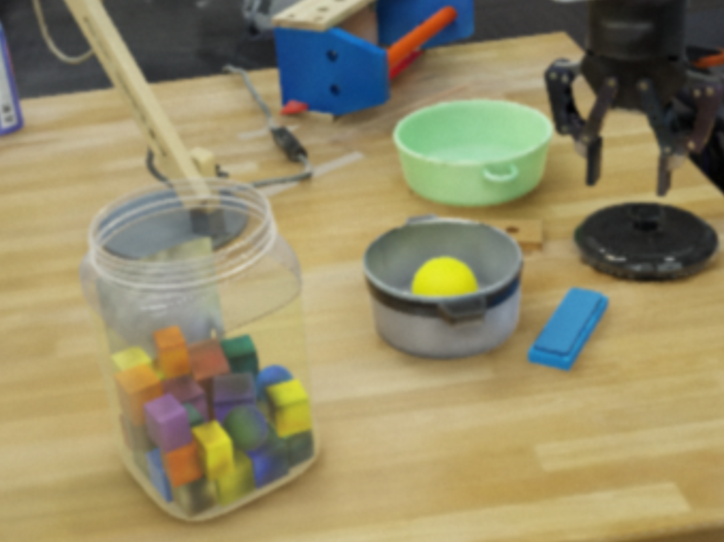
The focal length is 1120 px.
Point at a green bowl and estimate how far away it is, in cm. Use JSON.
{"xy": [485, 156], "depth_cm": 117.0}
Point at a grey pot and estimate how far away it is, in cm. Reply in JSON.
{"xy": [396, 325], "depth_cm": 86.1}
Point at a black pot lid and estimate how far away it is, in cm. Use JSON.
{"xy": [678, 237], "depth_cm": 94.9}
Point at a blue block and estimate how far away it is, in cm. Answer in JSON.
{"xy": [586, 310], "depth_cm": 87.9}
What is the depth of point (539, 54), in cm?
143.0
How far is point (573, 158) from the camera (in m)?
1.153
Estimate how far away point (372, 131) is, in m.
1.266
